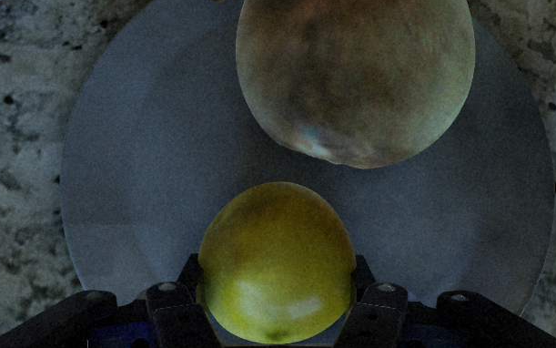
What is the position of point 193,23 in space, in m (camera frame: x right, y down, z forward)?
(-0.042, -0.075, 0.240)

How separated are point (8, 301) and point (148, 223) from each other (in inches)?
2.80

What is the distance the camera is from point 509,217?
21.6 cm

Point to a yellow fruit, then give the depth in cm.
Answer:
(289, 282), 15.5 cm

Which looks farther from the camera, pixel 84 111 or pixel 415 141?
pixel 84 111

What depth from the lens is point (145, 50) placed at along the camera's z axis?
23.4 cm

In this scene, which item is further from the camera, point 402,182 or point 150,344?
point 402,182

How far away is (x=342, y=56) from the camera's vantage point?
0.141 meters

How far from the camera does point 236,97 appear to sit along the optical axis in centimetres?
23.1

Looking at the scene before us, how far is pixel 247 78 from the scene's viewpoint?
0.170 meters

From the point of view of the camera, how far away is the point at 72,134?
220 millimetres

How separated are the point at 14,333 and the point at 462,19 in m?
0.155

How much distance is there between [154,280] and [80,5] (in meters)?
0.150

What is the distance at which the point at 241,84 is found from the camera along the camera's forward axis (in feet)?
0.594

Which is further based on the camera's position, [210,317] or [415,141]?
[210,317]

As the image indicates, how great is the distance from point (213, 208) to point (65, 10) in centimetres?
13.4

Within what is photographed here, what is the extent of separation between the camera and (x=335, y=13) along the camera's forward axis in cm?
13.7

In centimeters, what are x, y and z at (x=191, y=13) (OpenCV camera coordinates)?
(-4.3, -8.0, 24.0)
